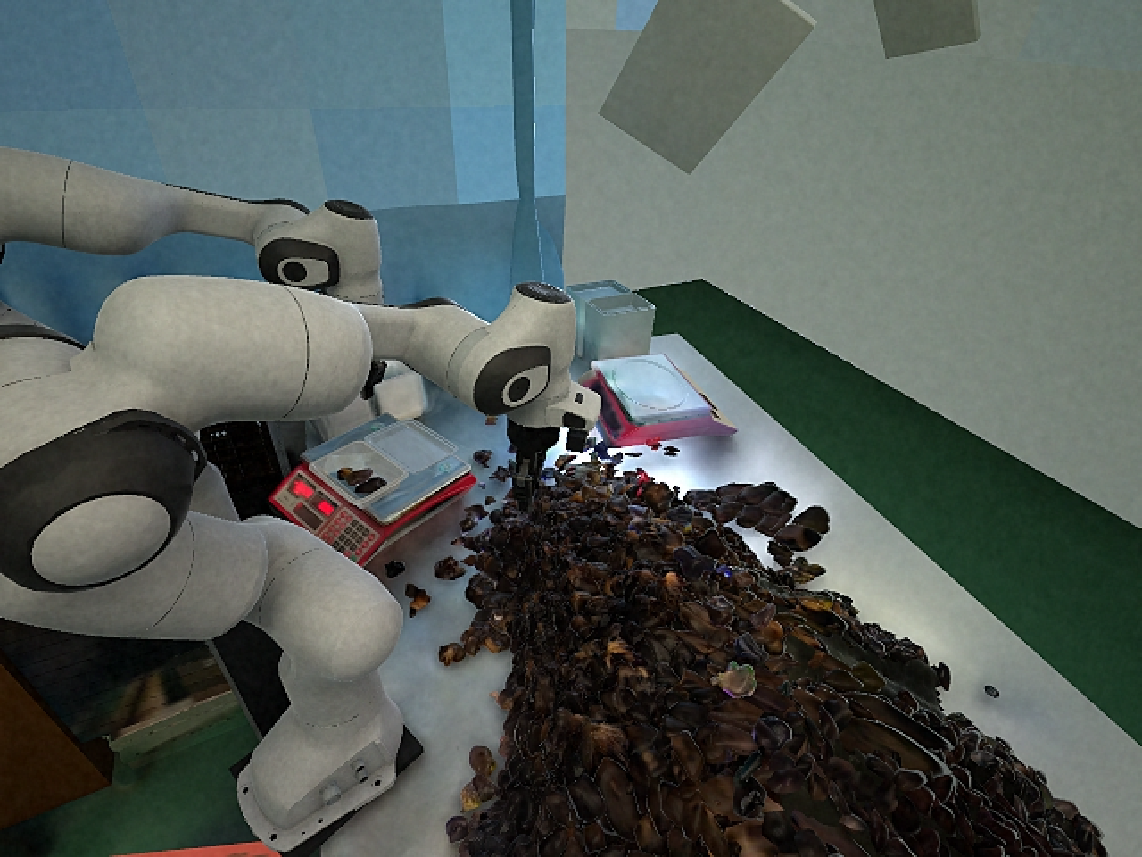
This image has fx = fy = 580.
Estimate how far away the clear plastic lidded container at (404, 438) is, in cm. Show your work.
Physical size ~ 25.2 cm
Opposite edges: (332, 488), (438, 434)
Apparent size = sqrt((438 - 332)**2 + (488 - 434)**2) = 119 px
Depth = focal length * physical size / apparent size = 580 * 25.2 / 119 = 122.8 cm
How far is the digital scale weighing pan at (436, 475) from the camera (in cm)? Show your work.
Physical size ~ 21.9 cm
Opposite edges: (371, 515), (460, 458)
Apparent size = sqrt((460 - 371)**2 + (515 - 458)**2) = 106 px
Depth = focal length * physical size / apparent size = 580 * 21.9 / 106 = 119.8 cm
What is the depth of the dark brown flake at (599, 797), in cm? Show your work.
Physical size ~ 9.2 cm
Opposite edges: (569, 797), (645, 797)
Apparent size = 645 - 569 = 76 px
Depth = focal length * physical size / apparent size = 580 * 9.2 / 76 = 70.2 cm
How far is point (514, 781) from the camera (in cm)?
80.0
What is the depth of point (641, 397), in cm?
147.4
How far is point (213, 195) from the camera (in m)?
0.88
